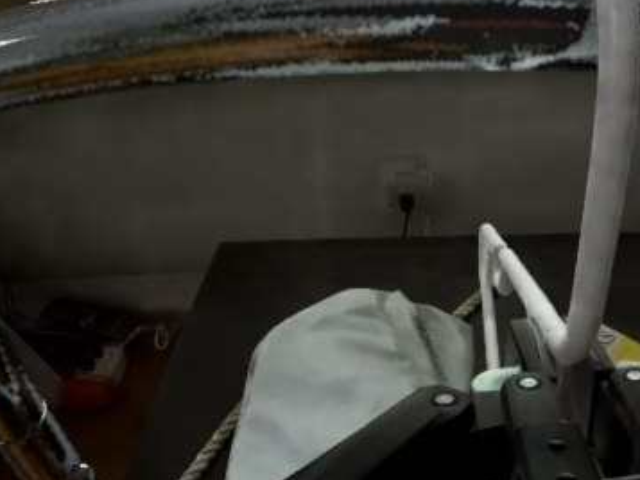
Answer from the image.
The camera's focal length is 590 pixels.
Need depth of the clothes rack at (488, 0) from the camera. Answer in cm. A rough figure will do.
9 cm

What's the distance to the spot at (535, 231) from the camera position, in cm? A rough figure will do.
120 cm

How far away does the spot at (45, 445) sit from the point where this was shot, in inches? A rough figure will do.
7 in

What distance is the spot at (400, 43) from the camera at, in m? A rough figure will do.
0.09 m

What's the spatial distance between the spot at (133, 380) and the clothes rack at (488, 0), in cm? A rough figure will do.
131 cm

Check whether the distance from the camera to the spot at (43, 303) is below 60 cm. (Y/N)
N

